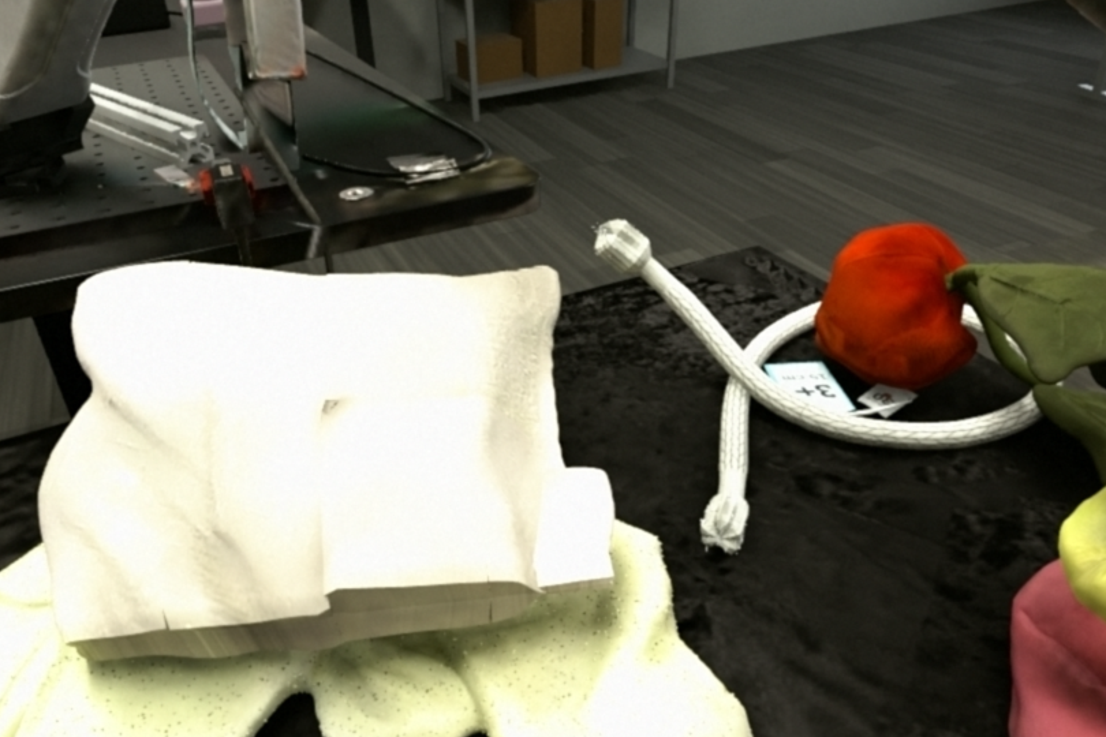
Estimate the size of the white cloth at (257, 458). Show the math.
Actual span ≈ 17.8 cm
Edge pixels: (48, 463), (560, 451)
Apparent span = √((560 - 48)² + (463 - 451)²) = 512 px
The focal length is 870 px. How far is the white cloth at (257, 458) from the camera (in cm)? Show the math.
Distance = focal length × actual span / apparent span = 870 × 17.8 / 512 = 30.2 cm
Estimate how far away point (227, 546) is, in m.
0.273
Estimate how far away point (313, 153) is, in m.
0.632
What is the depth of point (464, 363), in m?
0.314
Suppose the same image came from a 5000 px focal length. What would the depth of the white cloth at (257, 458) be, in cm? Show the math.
Distance = focal length × actual span / apparent span = 5000 × 17.8 / 512 = 173.8 cm
